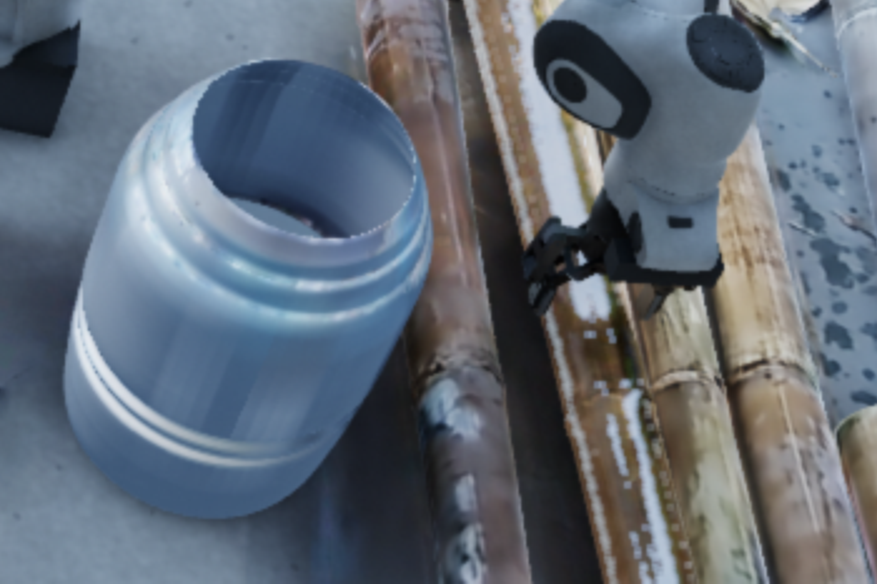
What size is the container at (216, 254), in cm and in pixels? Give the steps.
True size ≈ 37.2 cm
Edges: (135, 498), (347, 75)
Apparent size = √((347 - 135)² + (498 - 75)²) = 473 px
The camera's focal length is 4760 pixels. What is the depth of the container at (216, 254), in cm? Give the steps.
Distance = focal length · true size / apparent size = 4760 · 37.2 / 473 = 374.4 cm
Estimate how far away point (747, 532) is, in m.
3.843
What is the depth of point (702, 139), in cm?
368.0
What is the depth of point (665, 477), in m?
3.797
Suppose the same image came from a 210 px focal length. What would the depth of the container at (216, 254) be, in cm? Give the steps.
Distance = focal length · true size / apparent size = 210 · 37.2 / 473 = 16.5 cm
